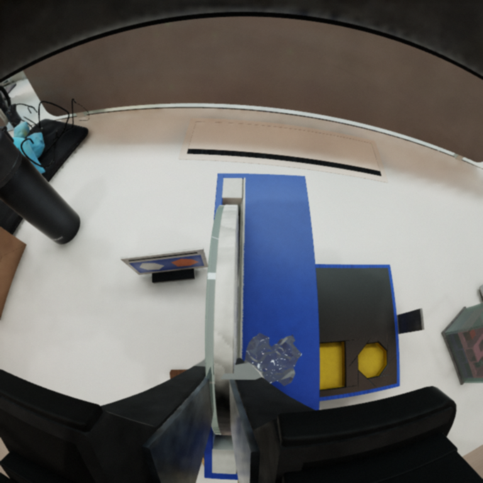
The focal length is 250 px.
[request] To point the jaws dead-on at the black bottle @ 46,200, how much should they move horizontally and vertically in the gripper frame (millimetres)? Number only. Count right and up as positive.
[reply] -261, 106
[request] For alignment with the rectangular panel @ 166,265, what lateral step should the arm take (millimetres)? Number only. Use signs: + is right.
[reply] -88
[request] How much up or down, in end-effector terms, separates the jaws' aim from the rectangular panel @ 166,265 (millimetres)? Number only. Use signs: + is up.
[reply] 18
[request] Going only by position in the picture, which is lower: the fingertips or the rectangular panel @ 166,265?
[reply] the fingertips
